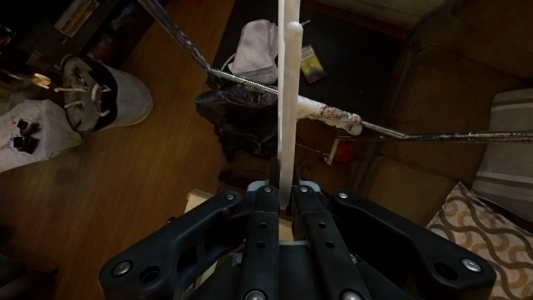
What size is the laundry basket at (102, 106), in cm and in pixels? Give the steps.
Real size: about 39.0 cm
Opposite edges: (97, 61), (110, 127)
Size in pixels = sqrt((110 - 97)^2 + (127 - 61)^2) = 67 px
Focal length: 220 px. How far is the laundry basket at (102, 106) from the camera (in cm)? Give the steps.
Depth = focal length * real size / size in pixels = 220 * 39.0 / 67 = 128.1 cm
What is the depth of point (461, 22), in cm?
102.9
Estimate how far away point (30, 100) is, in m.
1.405
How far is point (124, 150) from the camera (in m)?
1.592
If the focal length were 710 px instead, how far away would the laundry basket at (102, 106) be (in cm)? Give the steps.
Depth = focal length * real size / size in pixels = 710 * 39.0 / 67 = 413.3 cm
